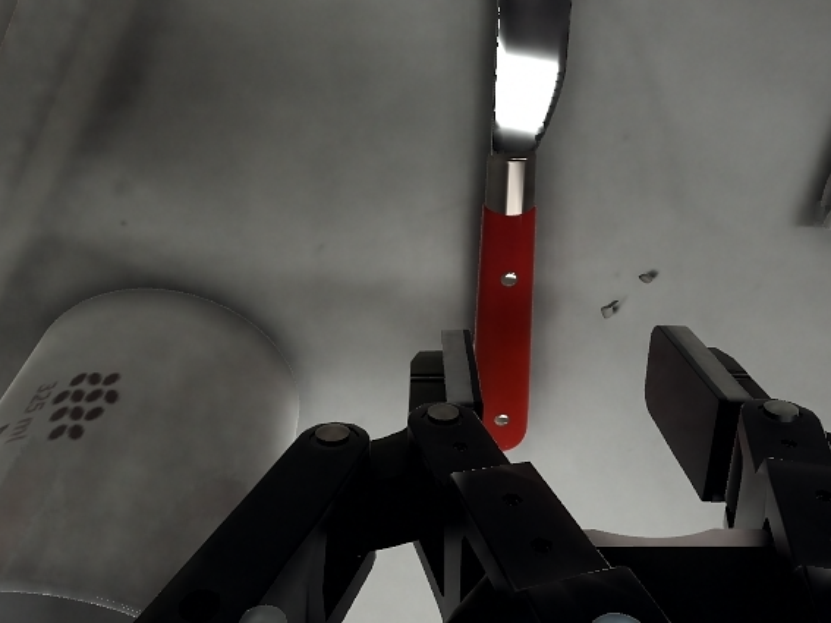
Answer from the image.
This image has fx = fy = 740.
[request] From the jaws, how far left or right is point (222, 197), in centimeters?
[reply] left: 8.4
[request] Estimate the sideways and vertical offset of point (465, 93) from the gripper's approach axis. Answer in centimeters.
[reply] left: 2.1 / up: 5.8
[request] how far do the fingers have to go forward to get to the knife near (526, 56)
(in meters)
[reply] 0.024
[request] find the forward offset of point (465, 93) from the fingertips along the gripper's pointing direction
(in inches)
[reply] 1.2
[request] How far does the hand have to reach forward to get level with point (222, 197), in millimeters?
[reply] 35
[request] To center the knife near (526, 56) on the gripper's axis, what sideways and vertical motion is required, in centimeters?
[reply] left: 0.8 / up: 6.7
